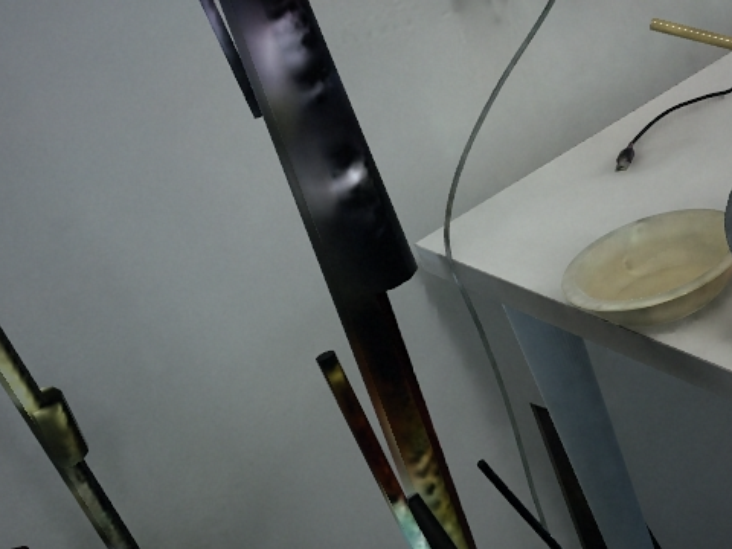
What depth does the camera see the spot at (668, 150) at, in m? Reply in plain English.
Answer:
Estimated at 1.58 metres.
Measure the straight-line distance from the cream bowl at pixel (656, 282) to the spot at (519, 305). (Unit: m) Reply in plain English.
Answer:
Around 0.16 metres.
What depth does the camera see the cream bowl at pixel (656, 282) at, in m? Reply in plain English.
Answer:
Roughly 1.35 metres from the viewpoint.
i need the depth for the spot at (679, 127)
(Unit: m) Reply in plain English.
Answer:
Approximately 1.62 metres.
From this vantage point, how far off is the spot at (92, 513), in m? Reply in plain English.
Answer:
The depth is 1.36 metres.
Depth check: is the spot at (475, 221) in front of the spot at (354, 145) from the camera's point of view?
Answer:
No.
